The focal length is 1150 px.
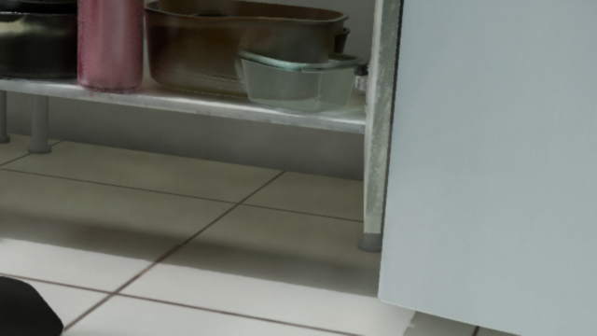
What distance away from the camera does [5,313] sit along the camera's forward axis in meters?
1.30

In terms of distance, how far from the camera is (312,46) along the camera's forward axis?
1.53 metres

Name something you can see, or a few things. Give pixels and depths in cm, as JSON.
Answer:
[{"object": "clear container", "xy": [284, 91], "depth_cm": 149.9}, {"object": "pink plastic bottle", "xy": [105, 25], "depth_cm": 152.3}]

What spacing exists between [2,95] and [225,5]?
0.65 m

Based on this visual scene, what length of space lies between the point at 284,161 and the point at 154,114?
0.27 metres

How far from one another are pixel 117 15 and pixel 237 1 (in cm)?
26.0

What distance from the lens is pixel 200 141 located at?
7.109ft

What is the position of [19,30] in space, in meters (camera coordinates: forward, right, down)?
(1.574, -0.383, -0.189)

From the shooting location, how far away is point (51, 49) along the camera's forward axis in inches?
62.47

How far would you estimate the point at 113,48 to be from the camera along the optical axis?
5.022ft

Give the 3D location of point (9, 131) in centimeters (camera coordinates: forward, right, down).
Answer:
(228.5, -57.5, -7.3)

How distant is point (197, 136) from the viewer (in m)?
2.17

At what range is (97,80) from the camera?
1.54m

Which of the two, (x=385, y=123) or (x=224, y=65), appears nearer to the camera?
(x=385, y=123)

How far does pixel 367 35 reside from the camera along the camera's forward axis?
196.9 centimetres

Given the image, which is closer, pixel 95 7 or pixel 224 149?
pixel 95 7

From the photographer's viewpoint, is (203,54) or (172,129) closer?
(203,54)

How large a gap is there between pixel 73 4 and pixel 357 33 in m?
0.56
